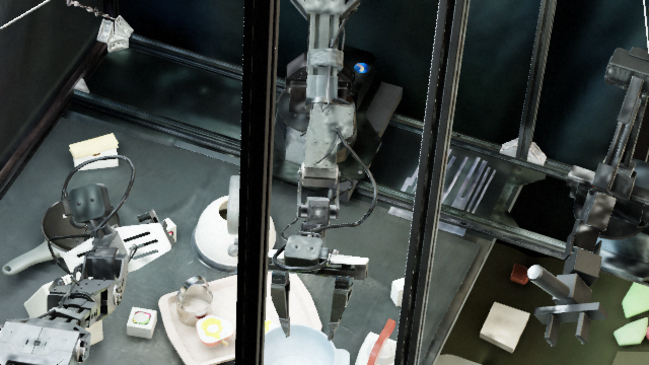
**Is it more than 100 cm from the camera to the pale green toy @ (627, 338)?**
yes

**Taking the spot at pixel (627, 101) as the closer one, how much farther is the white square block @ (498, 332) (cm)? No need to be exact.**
49

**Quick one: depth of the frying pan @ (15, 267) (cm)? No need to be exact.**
265

